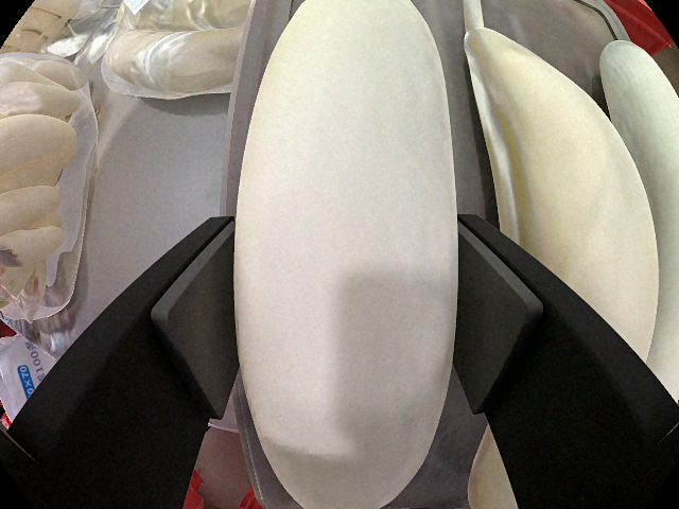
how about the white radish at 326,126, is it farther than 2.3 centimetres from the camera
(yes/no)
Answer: yes
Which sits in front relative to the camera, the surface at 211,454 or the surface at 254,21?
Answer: surface at 254,21
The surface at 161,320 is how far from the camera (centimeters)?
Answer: 3.0
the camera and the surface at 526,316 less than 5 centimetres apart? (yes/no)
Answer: yes
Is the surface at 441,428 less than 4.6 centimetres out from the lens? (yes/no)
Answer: no
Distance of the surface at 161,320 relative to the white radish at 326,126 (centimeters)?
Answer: 3.4
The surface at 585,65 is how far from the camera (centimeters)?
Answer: 7.7
